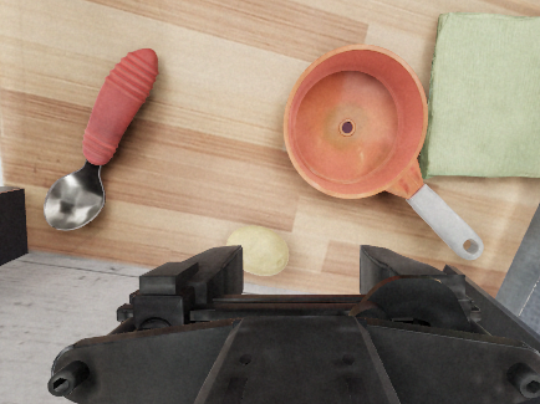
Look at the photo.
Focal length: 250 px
Query: How much distance separates the camera from point (350,68)?
a) 16.2 centimetres b) 7.6 centimetres
Result: a
Query: which direction should the robot hand go, and how much, to face the green towel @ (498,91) straight on
a) 12.6 centimetres right, then 9.8 centimetres down b) 12.6 centimetres left, then 9.8 centimetres down c) 12.6 centimetres left, then 9.8 centimetres up d) 12.6 centimetres right, then 9.8 centimetres up
Result: d
Query: What's the distance between the gripper's fingertips and the orange pan @ (360,91)?
a) 12.2 centimetres b) 26.7 centimetres
Result: a
Query: What's the depth to the yellow potato?
a) 4.0 centimetres b) 16.1 centimetres c) 8.1 centimetres
Result: b
Query: Vertical misalignment, gripper frame, to point (32,152): how much and which way?
a) 5.9 centimetres up b) 5.9 centimetres down
Result: a
Query: In tool terms, how much left/right and up/down until the tool tip points at the red-handled utensil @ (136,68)?
a) 9.6 centimetres left, then 10.5 centimetres down b) 9.6 centimetres right, then 10.5 centimetres down c) 9.6 centimetres right, then 10.5 centimetres up d) 9.6 centimetres left, then 10.5 centimetres up
Result: d
Query: To get the tool pointing straight at point (350,68), which way do I go and by how much?
a) 3.1 centimetres right, then 11.3 centimetres down b) 3.1 centimetres left, then 11.3 centimetres down c) 3.1 centimetres right, then 11.3 centimetres up d) 3.1 centimetres left, then 11.3 centimetres up
Result: c
